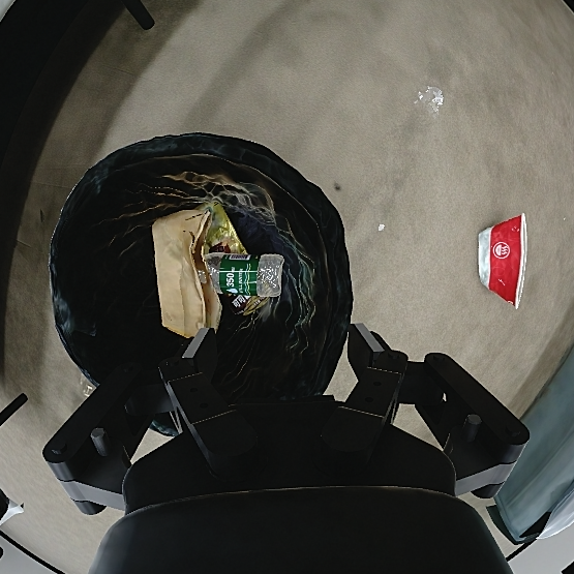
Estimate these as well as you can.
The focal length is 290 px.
Give me the depth of the crumpled brown paper bag @ (181, 292). Give it in centimeters. -> around 35 cm
From this vantage point, how far off is the squashed red paper container @ (503, 267) in centimeters? -> around 45 cm
How far are the clear plastic bottle @ (243, 268) and the crumpled brown paper bag @ (181, 292) from each other in centimeters? -> around 9 cm
What's the depth to point (370, 309) in centimeters? -> around 50 cm
From where the camera is, is point (529, 344) the more distant one compared to the clear plastic bottle @ (243, 268)? (yes/no) -> yes
Depth estimate for point (157, 239), please. Give it in centimeters. -> around 33 cm
What is the distance between the camera and point (279, 243) in centimeters? -> around 42 cm
If I'm looking through this camera, how far away is point (89, 208) in centimeters? -> around 21 cm
